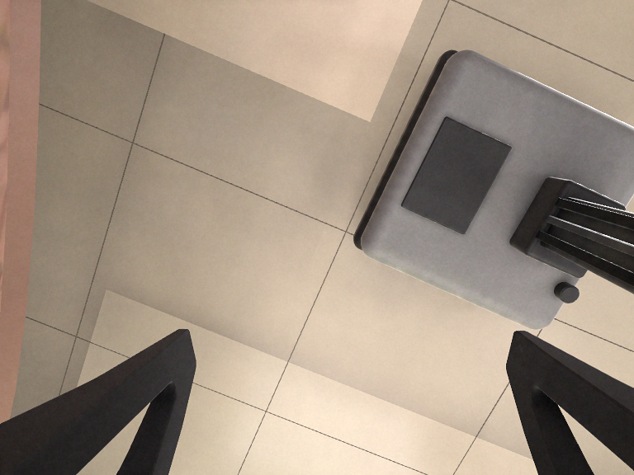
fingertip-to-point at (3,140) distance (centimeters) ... 26
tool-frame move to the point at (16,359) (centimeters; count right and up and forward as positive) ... [-24, -15, 13]
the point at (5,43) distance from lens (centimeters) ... 24
